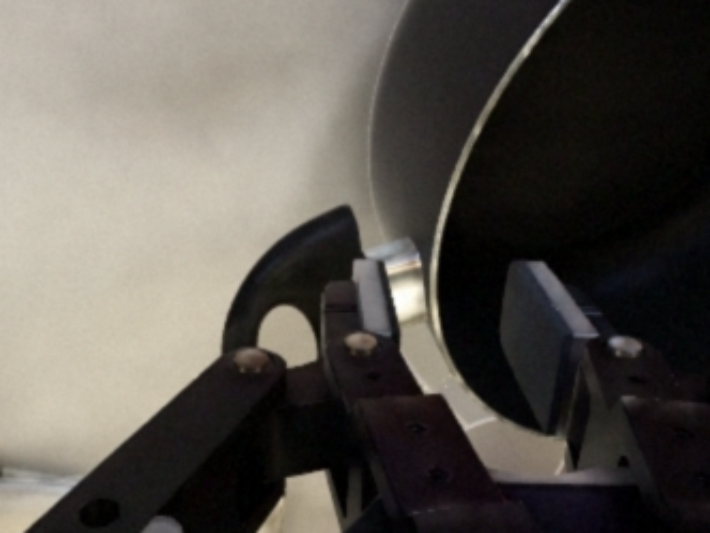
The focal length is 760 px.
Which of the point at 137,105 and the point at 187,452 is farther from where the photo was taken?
the point at 137,105

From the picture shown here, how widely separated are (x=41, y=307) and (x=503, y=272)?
22.6 centimetres

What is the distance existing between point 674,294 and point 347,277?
0.766 ft

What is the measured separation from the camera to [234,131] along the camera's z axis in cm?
31.1

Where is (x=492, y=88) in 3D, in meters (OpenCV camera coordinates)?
(0.037, -0.048, 0.212)

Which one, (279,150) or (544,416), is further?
(279,150)

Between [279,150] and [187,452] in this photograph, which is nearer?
[187,452]

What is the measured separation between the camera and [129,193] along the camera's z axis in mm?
313

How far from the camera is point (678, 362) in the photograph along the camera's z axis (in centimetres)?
37.3

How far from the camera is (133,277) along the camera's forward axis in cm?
33.8

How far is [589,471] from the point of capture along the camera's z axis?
102 mm

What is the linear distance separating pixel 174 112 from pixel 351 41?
76 mm

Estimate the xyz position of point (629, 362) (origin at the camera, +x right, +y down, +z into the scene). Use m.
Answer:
(0.044, 0.016, 0.125)

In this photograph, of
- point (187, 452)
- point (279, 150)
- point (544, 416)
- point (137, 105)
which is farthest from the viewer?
point (279, 150)

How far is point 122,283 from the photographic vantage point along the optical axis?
0.338 metres

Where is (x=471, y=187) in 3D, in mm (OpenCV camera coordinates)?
(54, -37, 363)

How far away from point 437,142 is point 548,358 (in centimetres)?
10.6

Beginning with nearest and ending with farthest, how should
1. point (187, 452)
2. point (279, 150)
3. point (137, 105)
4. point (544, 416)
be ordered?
1. point (187, 452)
2. point (544, 416)
3. point (137, 105)
4. point (279, 150)

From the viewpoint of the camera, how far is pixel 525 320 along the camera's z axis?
0.158 m

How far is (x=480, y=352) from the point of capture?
341 millimetres

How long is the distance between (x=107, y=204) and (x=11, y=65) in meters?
0.068

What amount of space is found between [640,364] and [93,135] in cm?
23.5

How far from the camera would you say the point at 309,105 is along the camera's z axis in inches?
12.38
